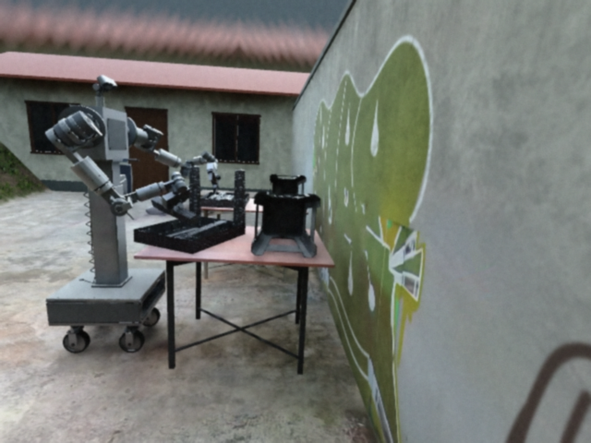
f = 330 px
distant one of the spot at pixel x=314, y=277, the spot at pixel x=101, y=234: spot at pixel x=314, y=277
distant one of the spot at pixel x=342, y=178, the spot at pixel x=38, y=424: spot at pixel x=342, y=178
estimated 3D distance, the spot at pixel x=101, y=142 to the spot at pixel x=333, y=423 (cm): 192
